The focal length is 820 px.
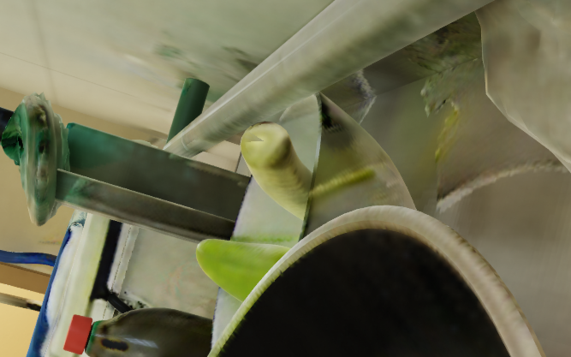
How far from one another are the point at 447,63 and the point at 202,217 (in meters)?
0.168

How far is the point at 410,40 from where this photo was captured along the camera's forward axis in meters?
0.212

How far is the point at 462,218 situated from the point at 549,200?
0.068 meters

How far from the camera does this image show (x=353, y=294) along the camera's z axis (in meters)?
0.273

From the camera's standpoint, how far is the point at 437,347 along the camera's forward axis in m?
0.247

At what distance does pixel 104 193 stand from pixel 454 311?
30.0cm

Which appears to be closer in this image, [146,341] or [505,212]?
[505,212]

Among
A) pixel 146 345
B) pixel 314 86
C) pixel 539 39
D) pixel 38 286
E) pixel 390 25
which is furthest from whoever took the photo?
pixel 38 286

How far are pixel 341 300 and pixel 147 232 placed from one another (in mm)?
479

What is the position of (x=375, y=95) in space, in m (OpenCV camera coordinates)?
(0.060, -0.055, 0.547)

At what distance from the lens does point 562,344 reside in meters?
0.271

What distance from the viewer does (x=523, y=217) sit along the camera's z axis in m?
0.320

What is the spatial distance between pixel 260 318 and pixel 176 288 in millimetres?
447

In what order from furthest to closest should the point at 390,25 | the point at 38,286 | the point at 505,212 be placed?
the point at 38,286 > the point at 505,212 > the point at 390,25

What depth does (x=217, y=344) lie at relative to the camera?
337 millimetres

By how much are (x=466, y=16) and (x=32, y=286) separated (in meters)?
1.076

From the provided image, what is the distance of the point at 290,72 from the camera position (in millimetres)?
289

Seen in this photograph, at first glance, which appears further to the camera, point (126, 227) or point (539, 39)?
point (126, 227)

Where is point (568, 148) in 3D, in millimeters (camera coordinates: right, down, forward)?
(63, -7, 182)

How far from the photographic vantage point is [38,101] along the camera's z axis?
1.538 feet

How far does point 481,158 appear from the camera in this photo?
37.1 cm

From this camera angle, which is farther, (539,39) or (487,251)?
(487,251)

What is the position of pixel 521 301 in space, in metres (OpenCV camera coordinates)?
(0.088, 0.046, 0.302)
